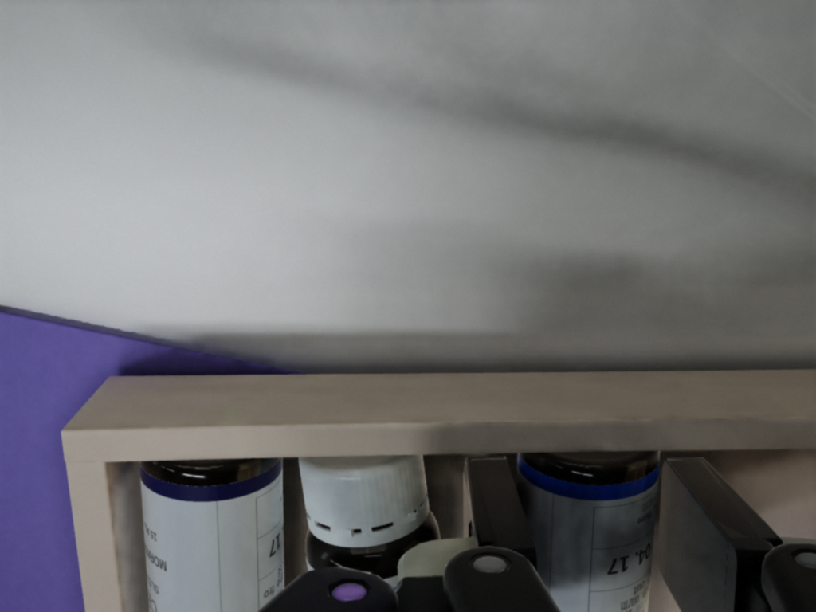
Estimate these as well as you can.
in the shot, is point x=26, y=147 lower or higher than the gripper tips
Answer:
Higher.
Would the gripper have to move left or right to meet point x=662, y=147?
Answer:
Right.
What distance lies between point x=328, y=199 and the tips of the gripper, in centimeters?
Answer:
Roughly 7.1 centimeters.
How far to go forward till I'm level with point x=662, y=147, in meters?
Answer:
Roughly 0.010 meters.
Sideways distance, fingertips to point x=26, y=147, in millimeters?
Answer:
96 millimeters to the left.
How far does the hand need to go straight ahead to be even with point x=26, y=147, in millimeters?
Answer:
Roughly 10 millimeters.
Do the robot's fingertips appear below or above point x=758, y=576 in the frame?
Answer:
Above.
